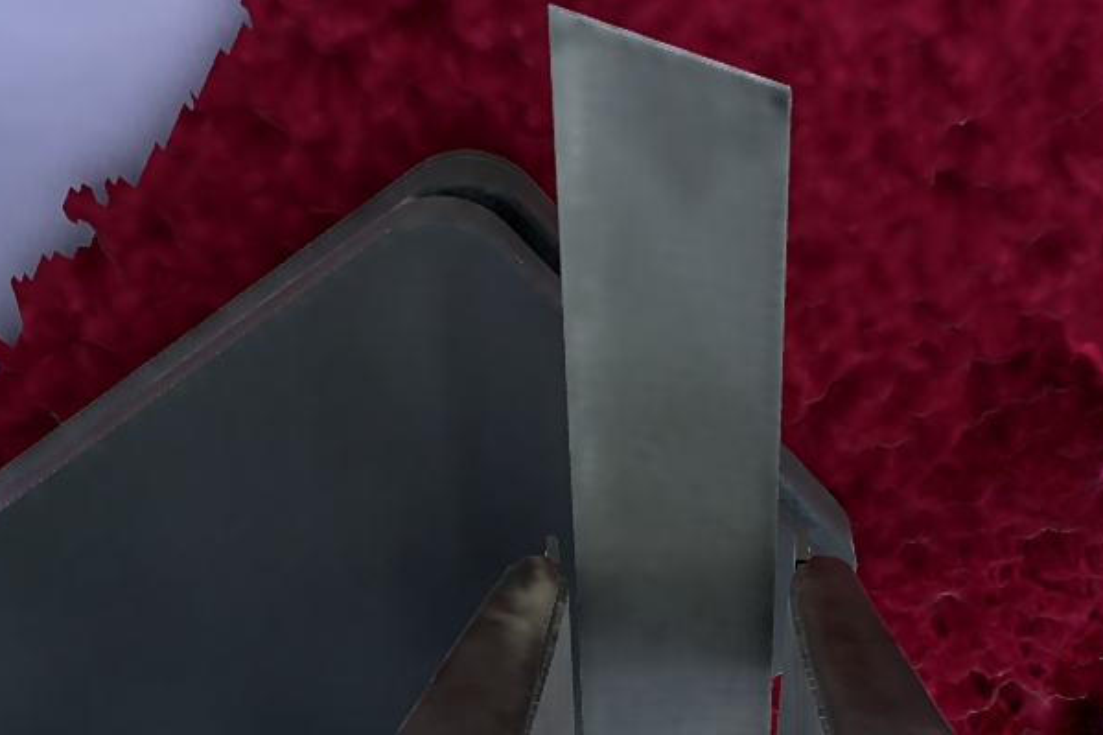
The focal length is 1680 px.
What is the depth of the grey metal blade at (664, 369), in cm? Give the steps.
Real size ~ 1.5 cm
Endpoints: (565, 369), (782, 369)
Size in pixels = 782 - 565 = 217 px
Distance = focal length * real size / size in pixels = 1680 * 1.5 / 217 = 11.6 cm
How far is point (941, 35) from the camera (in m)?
0.165
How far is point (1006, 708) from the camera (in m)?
0.220
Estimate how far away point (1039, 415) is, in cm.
19.1
